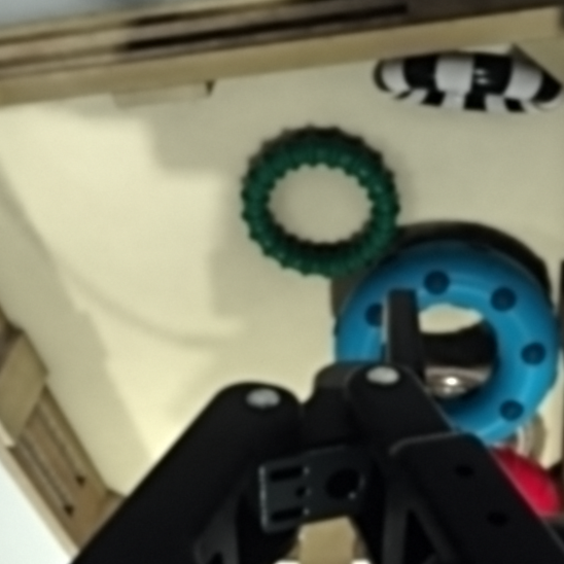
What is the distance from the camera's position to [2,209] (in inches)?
13.39

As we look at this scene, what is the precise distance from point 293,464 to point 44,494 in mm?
311

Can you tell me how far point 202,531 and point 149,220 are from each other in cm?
25.1

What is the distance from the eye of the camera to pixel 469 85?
22.3 cm

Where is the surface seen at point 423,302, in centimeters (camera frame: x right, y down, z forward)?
(5.6, 0.8, 30.7)

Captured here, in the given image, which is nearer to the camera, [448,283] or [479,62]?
[479,62]

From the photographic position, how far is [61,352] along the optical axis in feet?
1.277

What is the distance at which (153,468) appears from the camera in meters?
0.102

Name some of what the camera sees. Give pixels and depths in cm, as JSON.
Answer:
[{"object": "dark green ring", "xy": [261, 180], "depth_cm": 30.1}]

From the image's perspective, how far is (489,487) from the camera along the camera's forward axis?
89mm

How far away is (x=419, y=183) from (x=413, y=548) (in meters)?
0.221

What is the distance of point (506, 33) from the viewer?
21.8 cm

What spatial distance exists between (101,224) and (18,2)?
0.088m

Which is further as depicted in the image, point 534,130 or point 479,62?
point 534,130

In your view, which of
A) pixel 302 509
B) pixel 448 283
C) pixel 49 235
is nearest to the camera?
pixel 302 509

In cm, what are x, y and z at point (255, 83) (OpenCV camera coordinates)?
(-0.9, -7.0, 29.0)

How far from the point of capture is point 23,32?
0.281 meters

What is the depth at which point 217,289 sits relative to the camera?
1.151 ft
